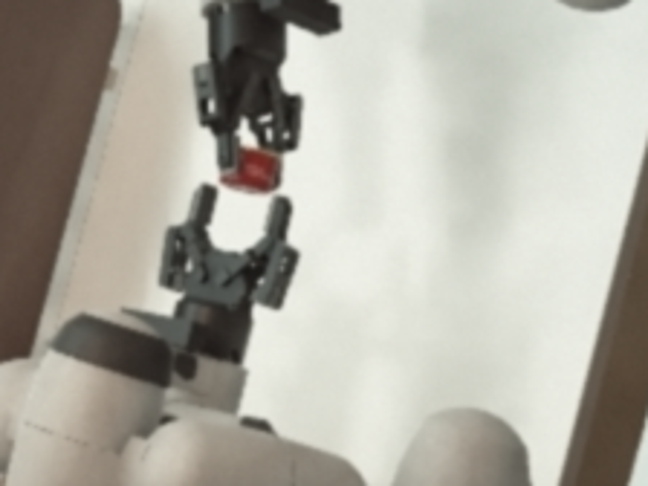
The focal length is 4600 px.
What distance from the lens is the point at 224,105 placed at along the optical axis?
4279 millimetres

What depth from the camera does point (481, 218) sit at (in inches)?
173.39

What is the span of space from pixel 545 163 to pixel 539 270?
0.345 ft

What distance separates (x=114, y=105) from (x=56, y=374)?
1.010 meters

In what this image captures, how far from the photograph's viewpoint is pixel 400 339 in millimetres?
4432

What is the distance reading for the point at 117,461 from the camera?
375.1 centimetres

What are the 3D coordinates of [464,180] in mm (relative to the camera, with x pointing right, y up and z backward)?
(135, 60, -4429)

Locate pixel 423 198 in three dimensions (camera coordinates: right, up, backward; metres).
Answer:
(0.097, 0.043, -4.455)

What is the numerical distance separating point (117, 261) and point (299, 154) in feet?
0.810

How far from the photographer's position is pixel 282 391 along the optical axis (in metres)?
4.511

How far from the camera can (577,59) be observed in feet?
14.359

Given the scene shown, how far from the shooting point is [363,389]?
444.7 cm

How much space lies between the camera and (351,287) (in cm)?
448.6
